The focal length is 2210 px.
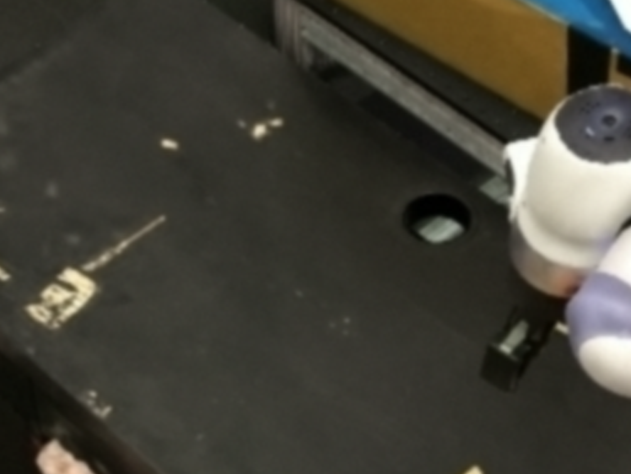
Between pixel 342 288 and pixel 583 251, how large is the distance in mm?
741

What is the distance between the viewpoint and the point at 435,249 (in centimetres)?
235.3

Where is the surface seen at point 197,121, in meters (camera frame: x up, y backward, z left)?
(0.130, -2.492, 0.133)

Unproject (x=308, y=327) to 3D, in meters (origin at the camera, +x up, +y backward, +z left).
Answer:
(-0.094, -2.287, 0.008)

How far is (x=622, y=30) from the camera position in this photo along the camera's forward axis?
2.230m

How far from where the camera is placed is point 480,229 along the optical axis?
2.370 metres

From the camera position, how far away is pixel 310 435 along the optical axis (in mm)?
2194

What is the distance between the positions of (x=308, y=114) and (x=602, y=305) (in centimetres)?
103.5

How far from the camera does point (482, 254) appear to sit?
234.7 centimetres

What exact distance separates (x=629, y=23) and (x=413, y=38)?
0.947 ft

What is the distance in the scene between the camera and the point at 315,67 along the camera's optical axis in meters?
2.574

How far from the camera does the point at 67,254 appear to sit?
2364mm

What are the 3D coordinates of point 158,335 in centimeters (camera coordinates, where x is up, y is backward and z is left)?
(-10.2, -228.6, 16.3)

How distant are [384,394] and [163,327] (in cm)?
24.5

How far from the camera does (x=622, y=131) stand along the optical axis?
1.517 m

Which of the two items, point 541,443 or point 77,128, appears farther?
point 77,128

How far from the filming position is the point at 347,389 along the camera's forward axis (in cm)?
223.2

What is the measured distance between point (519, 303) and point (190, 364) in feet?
2.058

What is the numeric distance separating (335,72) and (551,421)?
1499mm
